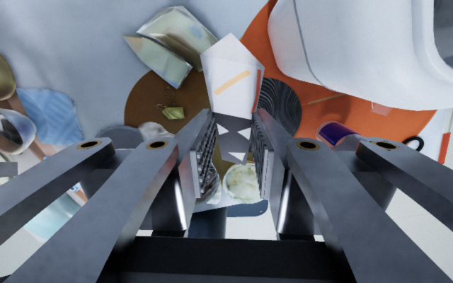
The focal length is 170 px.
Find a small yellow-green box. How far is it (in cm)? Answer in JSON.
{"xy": [177, 111], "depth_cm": 34.4}
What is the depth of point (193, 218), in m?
0.500
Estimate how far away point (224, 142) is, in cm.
10.8
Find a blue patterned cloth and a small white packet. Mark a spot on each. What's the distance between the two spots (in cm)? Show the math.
Blue patterned cloth: pixel (54, 115), depth ≈ 38.4 cm
Small white packet: pixel (238, 102), depth ≈ 9.7 cm
Gap across the image ≈ 40.3 cm
Depth gap = 38.4 − 9.7 = 28.7 cm
Distance = √(gap across the image² + depth gap²) = √(40.3² + 28.7²) = 49.5 cm
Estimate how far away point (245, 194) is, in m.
0.408
